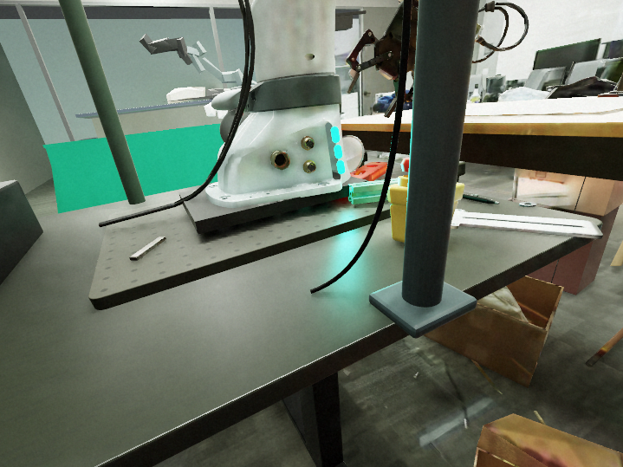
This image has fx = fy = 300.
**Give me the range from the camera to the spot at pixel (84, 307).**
26.2 cm

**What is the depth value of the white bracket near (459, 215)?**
38.0 cm

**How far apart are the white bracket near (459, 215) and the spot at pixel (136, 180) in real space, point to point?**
57.4 cm

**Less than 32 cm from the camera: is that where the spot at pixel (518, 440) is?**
Nope

